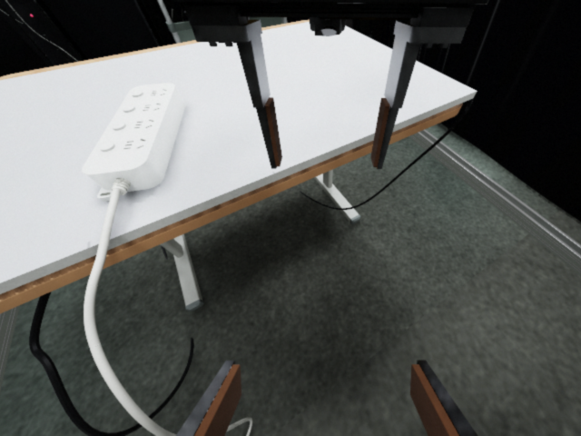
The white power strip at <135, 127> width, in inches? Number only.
3.5
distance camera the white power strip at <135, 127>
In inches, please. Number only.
11.0
